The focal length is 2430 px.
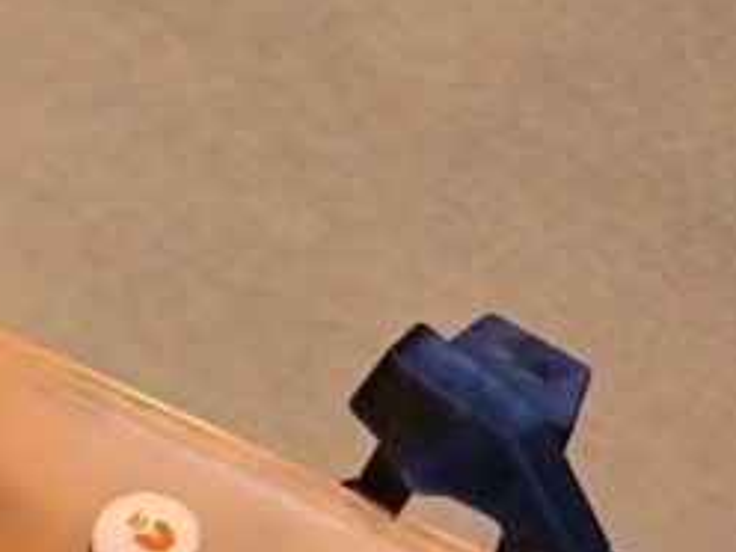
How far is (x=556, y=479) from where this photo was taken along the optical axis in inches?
28.74

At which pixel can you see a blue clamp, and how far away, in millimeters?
[485,425], 727 millimeters

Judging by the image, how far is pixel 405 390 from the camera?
0.74 meters

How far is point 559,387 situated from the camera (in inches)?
29.46

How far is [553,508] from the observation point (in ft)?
2.38

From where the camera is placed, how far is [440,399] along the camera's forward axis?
733 mm
